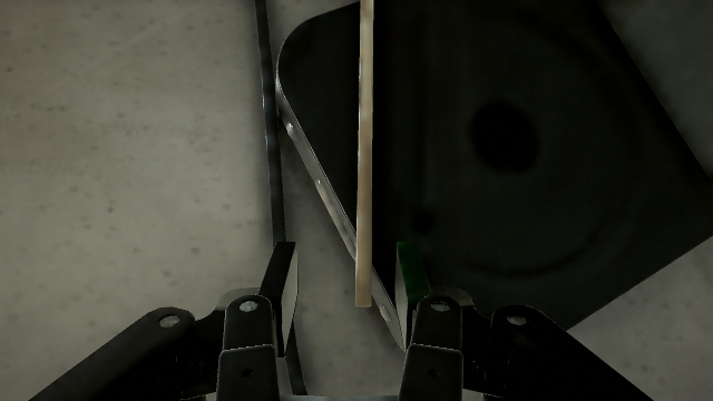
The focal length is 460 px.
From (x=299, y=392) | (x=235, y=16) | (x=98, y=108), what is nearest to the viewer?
(x=299, y=392)

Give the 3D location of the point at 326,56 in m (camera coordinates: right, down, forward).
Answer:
(-0.013, -0.064, 0.205)

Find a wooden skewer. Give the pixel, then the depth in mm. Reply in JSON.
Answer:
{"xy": [361, 266], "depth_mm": 180}

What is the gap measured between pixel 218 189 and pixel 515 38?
16.1 centimetres

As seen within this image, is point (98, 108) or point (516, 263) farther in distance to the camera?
point (98, 108)

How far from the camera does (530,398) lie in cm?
12.0

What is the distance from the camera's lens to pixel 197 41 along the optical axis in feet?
0.772

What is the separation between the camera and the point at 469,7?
22.4 cm

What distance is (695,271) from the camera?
0.257 meters

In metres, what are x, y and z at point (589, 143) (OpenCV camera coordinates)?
(0.111, -0.027, 0.219)

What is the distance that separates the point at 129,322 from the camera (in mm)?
200

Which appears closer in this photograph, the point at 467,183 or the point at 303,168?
the point at 467,183

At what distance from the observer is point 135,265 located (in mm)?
205

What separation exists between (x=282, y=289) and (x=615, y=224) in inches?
6.33

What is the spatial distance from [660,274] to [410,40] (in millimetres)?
185

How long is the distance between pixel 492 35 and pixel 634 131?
0.084 m

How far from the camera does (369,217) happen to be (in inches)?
7.30

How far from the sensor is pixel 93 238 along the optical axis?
0.205 m
